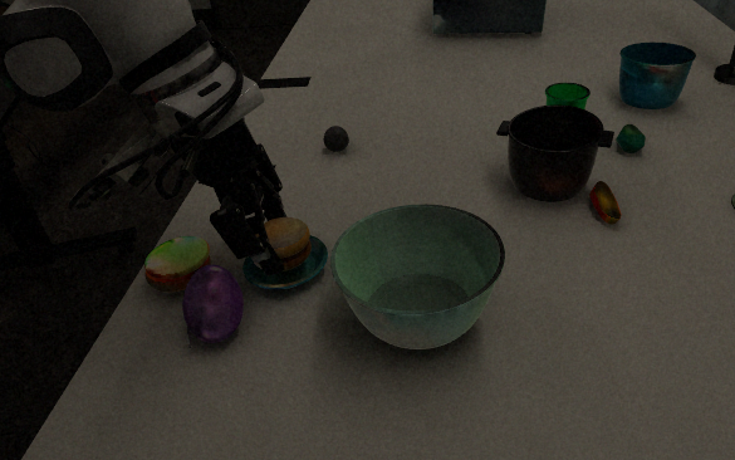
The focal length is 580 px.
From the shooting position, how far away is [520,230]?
693mm

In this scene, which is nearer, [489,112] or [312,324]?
[312,324]

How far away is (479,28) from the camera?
4.166ft

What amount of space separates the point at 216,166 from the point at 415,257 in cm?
22.8

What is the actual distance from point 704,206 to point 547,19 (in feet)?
2.600

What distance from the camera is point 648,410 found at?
47.7 centimetres

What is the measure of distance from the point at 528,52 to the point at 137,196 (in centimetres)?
179.6

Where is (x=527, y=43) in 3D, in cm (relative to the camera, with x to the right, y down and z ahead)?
(33.8, -39.5, 122.6)

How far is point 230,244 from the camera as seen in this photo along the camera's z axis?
563mm

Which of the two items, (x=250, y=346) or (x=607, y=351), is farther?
(x=250, y=346)

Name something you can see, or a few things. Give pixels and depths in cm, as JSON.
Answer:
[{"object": "round green-topped toy", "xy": [174, 262], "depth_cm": 64.9}, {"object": "pale green bowl", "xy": [416, 299], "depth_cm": 60.4}, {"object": "blue pot", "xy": [643, 71], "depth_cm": 88.9}, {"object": "black cooking pot", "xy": [548, 158], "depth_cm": 68.9}, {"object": "purple toy vegetable", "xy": [204, 318], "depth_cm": 55.2}]

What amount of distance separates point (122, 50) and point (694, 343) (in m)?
0.568

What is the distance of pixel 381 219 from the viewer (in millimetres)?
602

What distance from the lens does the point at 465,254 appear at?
1.964 feet

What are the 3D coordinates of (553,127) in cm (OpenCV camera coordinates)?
(25.3, -13.9, 78.5)

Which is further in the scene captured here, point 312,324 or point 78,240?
point 78,240

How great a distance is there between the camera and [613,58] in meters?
1.116

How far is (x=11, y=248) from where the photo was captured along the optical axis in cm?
217.6
